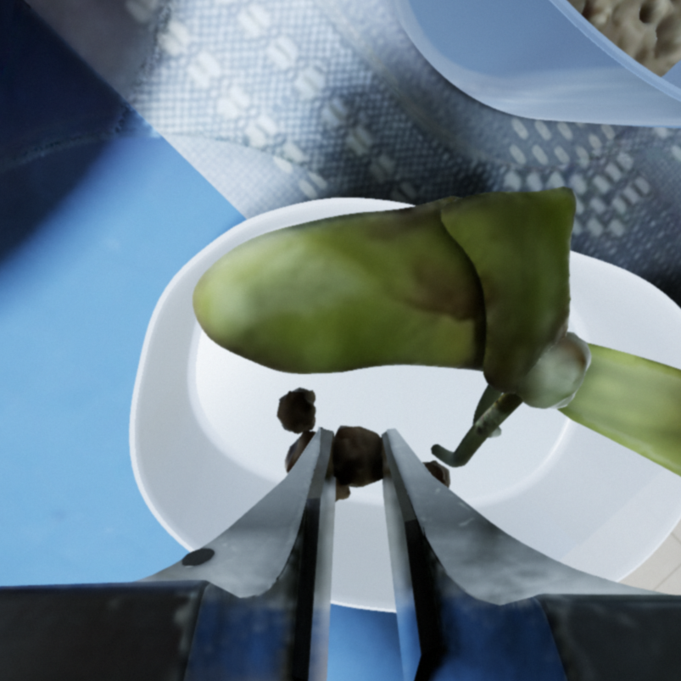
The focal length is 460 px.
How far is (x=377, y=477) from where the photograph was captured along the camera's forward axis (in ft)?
0.45

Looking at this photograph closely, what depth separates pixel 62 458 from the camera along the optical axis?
16.6cm

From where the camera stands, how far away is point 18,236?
0.15 m

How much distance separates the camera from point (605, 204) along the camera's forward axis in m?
0.17

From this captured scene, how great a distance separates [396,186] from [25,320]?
134 mm

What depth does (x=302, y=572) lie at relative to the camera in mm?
83

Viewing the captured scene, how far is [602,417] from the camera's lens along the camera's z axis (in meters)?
0.12

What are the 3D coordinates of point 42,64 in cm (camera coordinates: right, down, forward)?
(-9.0, -8.4, 13.5)

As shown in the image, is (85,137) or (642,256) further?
(642,256)

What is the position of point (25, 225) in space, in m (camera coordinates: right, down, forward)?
(-0.101, -0.037, 0.145)

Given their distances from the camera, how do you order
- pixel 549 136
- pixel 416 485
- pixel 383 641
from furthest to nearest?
pixel 383 641, pixel 549 136, pixel 416 485

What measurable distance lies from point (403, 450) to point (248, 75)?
0.12 metres

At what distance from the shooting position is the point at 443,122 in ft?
0.52

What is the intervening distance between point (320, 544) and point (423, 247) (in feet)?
0.21

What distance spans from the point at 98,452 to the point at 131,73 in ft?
0.42

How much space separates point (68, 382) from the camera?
0.16 m

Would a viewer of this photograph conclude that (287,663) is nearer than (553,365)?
Yes

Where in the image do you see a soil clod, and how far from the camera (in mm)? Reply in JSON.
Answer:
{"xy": [353, 459], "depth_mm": 134}
